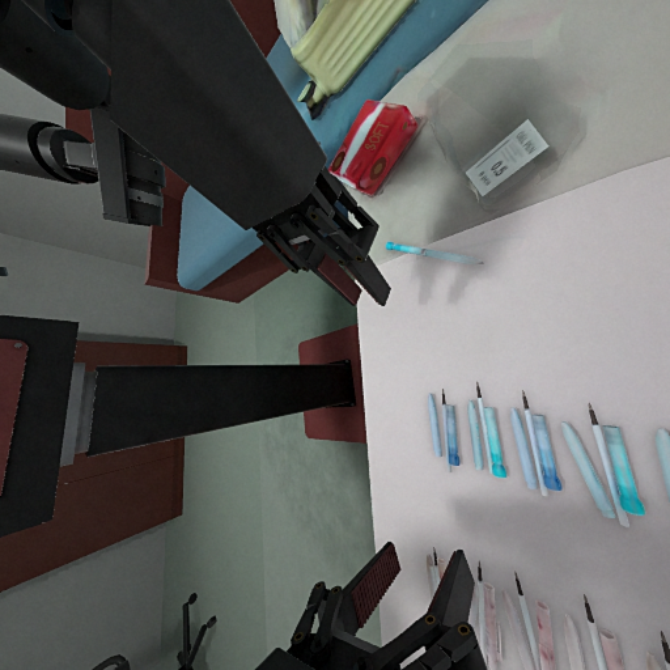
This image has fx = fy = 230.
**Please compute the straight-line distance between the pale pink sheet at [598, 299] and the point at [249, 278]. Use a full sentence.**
A string stretched from the pale pink sheet at [598, 299] to the point at [249, 278] would measure 1454 millimetres.

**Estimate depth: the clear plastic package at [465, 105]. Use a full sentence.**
The depth of the clear plastic package at [465, 105] is 311 millimetres.

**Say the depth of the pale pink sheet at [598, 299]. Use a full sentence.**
Measured from the camera, the pale pink sheet at [598, 299] is 236 millimetres away.

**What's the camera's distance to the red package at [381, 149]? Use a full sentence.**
The distance between the lens and the red package at [381, 149] is 377 millimetres.

